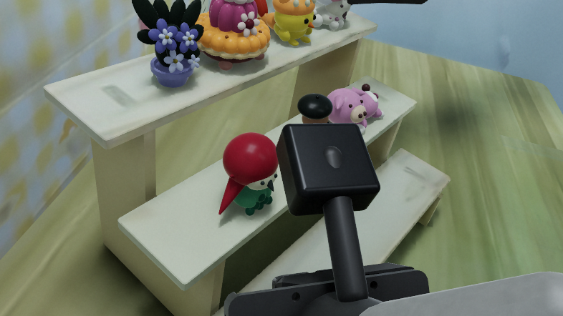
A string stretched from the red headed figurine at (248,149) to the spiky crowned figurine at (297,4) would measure 14 cm.
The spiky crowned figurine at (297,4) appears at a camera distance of 34 cm.
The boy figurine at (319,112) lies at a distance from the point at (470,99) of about 47 cm.
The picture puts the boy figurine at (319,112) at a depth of 31 cm.
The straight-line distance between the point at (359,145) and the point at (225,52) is 13 cm.
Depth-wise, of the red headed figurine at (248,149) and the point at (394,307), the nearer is the point at (394,307).
